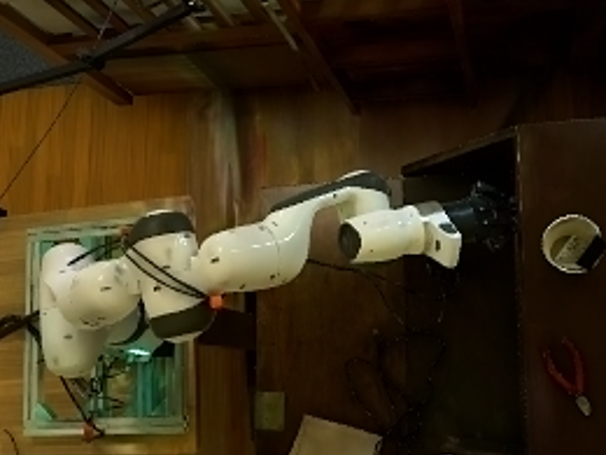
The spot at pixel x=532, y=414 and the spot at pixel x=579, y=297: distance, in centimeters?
about 21 centimeters
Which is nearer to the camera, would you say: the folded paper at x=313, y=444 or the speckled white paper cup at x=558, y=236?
the speckled white paper cup
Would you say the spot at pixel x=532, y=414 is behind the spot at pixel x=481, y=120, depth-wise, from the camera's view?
no
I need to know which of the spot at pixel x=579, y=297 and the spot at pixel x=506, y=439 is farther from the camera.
the spot at pixel x=506, y=439
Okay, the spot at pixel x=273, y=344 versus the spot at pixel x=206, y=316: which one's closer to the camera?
the spot at pixel x=206, y=316
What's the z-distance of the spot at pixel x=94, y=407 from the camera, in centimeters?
about 187 centimeters
